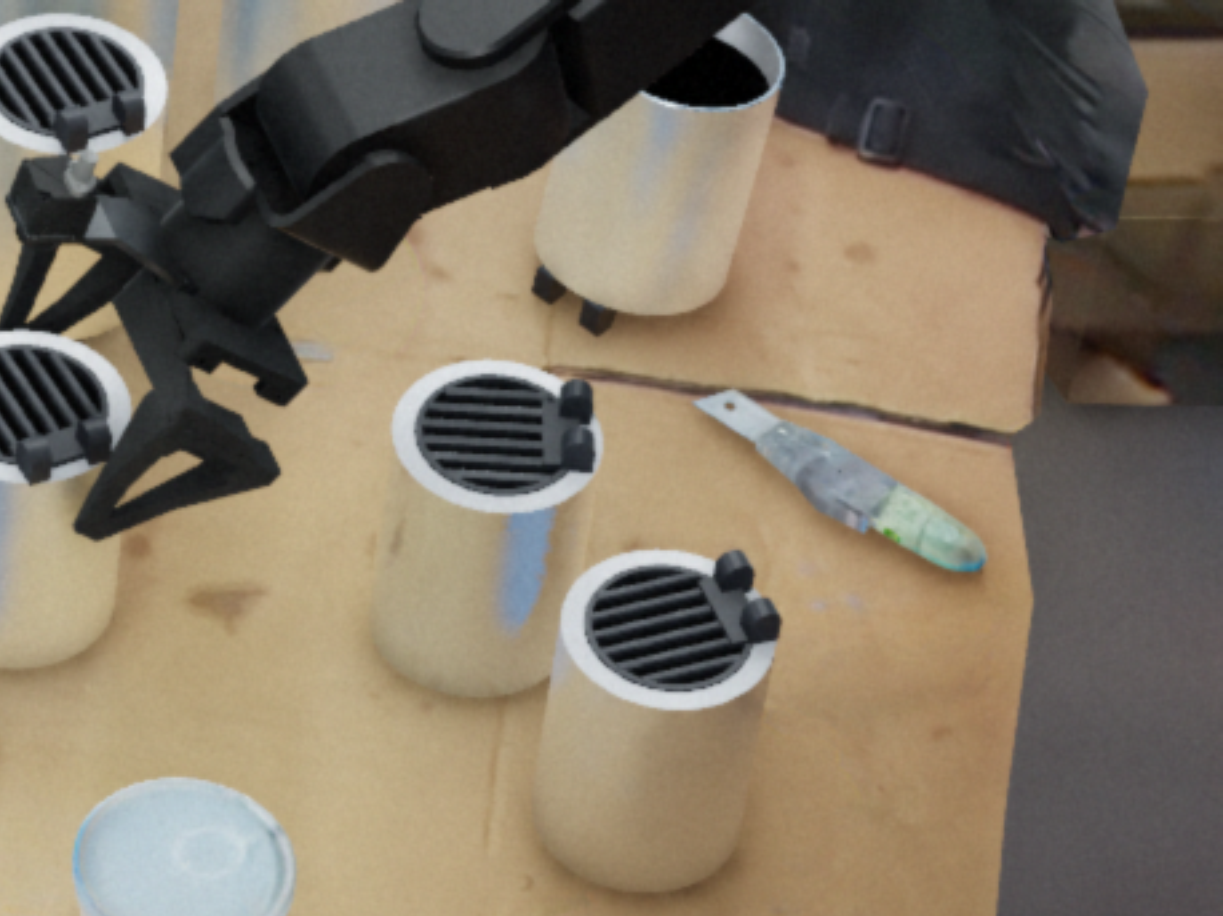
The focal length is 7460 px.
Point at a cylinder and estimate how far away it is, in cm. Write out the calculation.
Location: (452, 471)
Endpoints: (455, 694), (509, 360)
Size in the image = √((509 − 455)² + (694 − 360)²) = 338 px
Physical size ≈ 13.6 cm
Depth = focal length × physical size / size in the image = 7460 × 13.6 / 338 = 300.2 cm
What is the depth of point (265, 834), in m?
2.829
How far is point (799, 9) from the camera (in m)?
3.201
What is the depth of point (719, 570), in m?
2.877
